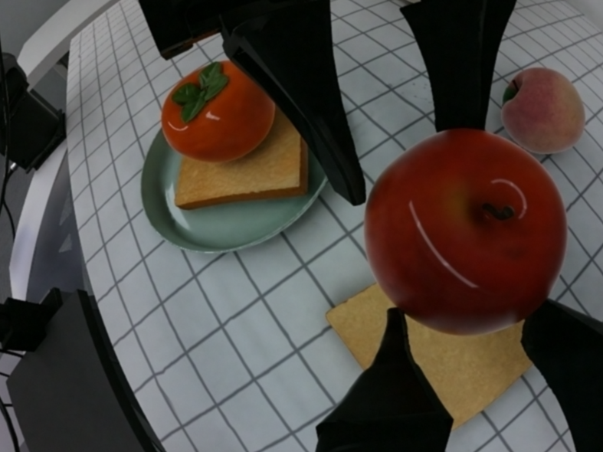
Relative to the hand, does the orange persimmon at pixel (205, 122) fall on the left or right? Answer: It's left for the orange persimmon at pixel (205, 122).
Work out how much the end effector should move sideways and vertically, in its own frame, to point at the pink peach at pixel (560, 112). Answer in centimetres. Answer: Move the gripper 11.1 centimetres to the right and 10.3 centimetres up.
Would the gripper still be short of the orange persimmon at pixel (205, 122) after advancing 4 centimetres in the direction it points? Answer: Yep.
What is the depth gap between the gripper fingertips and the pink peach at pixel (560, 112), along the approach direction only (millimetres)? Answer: That'd be 106 millimetres.
